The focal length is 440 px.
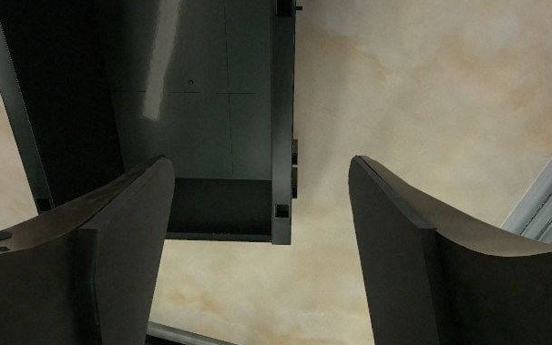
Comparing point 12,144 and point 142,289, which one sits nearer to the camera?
point 142,289

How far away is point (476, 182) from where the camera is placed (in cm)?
28.0

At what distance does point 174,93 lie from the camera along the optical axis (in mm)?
256

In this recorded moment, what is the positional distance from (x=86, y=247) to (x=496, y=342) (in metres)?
0.070

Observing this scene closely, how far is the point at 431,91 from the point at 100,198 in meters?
0.207

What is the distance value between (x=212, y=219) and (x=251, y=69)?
0.097m

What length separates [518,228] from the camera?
0.314 meters

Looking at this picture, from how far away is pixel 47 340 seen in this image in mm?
73

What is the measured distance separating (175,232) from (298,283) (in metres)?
0.108

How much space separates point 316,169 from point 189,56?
0.103m

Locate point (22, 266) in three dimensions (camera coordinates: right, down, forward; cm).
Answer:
(-3.7, 1.4, 6.4)

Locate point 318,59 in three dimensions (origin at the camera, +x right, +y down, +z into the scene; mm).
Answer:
(24, -63, 246)

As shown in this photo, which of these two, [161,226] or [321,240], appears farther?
[321,240]

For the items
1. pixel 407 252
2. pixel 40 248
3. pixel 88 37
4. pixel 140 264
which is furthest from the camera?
pixel 88 37

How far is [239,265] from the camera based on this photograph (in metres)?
0.321

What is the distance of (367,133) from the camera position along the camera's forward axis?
26.7 centimetres

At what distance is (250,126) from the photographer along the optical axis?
10.40 inches

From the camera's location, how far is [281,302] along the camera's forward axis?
0.337 meters

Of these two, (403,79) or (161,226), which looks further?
(403,79)

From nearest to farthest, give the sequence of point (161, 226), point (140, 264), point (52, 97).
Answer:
point (140, 264) < point (161, 226) < point (52, 97)

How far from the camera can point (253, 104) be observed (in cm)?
25.7

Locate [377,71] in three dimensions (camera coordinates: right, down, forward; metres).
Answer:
(0.057, -0.057, 0.248)
